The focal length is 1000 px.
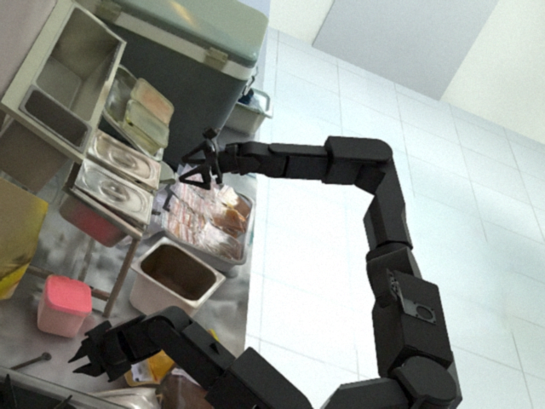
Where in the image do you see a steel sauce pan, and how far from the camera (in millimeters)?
(189, 274), 2259 millimeters

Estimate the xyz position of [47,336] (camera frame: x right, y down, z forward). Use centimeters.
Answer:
(-45.4, 26.5, 201.5)

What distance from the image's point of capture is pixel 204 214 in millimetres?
2498

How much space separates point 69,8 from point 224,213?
24.73 inches

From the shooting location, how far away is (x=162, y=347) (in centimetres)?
175.5

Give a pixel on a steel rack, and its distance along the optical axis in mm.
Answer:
(46, 38), 2157 mm

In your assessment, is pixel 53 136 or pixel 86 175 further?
pixel 86 175

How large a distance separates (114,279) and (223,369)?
0.595m

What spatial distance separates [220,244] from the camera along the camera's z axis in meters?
2.429

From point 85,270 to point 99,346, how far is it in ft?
1.142

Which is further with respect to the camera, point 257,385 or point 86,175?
point 86,175

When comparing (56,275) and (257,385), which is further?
(56,275)

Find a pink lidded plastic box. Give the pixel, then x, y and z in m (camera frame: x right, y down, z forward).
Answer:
(48, 324), at (-0.448, 0.240, 2.005)

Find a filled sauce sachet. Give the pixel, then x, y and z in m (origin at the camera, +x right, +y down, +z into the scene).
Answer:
(227, 247), at (-0.109, 0.105, 2.433)

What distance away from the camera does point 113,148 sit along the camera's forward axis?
217.9cm

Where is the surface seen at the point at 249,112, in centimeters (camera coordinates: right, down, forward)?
(-7.0, -27.5, 301.0)

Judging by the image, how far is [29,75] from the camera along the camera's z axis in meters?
2.007

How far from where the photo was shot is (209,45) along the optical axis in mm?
2533

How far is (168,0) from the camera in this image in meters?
2.620

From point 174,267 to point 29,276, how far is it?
1.068ft

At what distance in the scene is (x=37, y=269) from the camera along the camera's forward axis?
81.75 inches

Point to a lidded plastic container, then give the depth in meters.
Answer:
(159, 109), 2.383 meters
